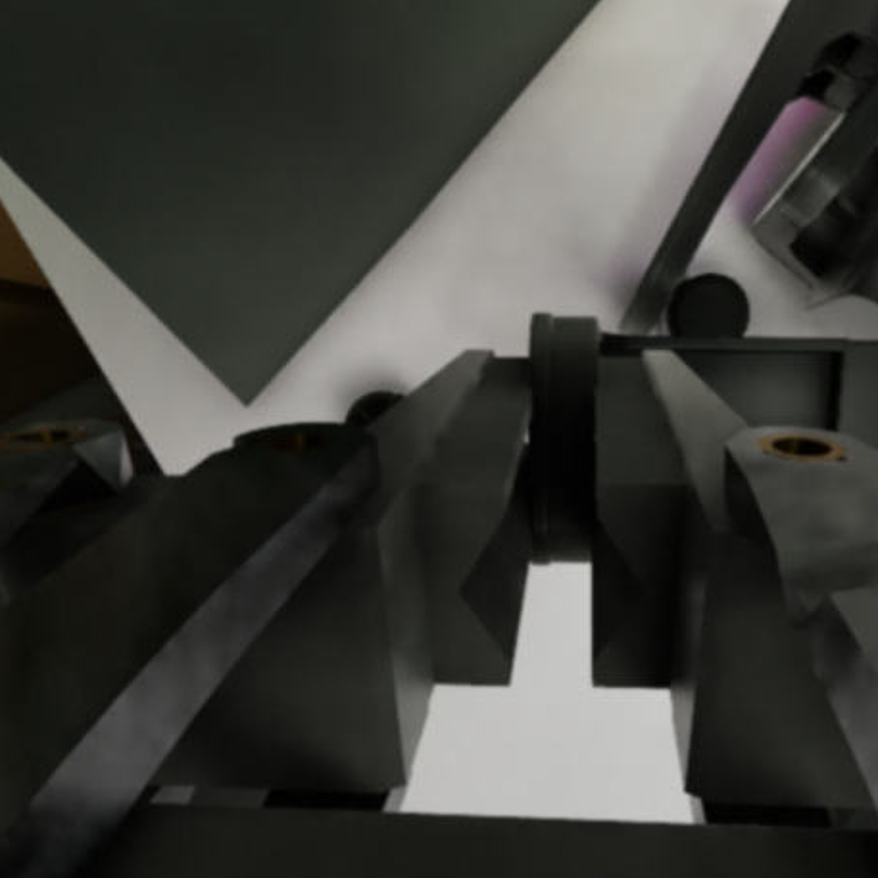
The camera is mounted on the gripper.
### Give me the in-plane correction for aiming the gripper at the black bracket at pixel x=813, y=31. Report lengths in cm. Answer in a sentence.
Slide 5.0 centimeters right and 6.5 centimeters up.

### What is the forward (approach-axis) distance from the jaw tips to the black bracket at pixel x=813, y=31 (cm)? Tell me briefly.
Looks like 7.5 centimeters.

